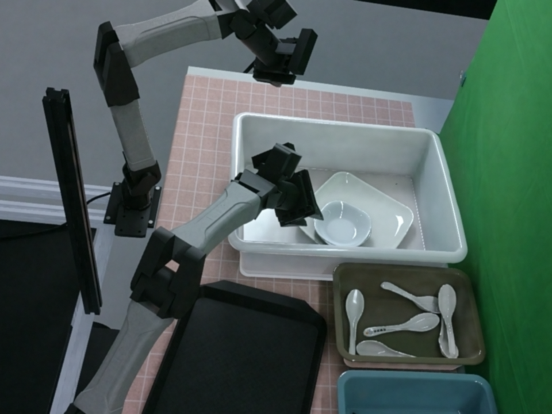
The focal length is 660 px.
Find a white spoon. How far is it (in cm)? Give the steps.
Pixel: (422, 321)
Opposite edges: (366, 336), (439, 318)
Apparent size = sqrt((439 - 366)^2 + (336 - 318)^2) = 75 px
Actual size: about 16.4 cm
Depth = focal length * actual size / apparent size = 660 * 16.4 / 75 = 144.3 cm
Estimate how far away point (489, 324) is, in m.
1.327
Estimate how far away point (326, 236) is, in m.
1.509
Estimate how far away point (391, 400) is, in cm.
127.9
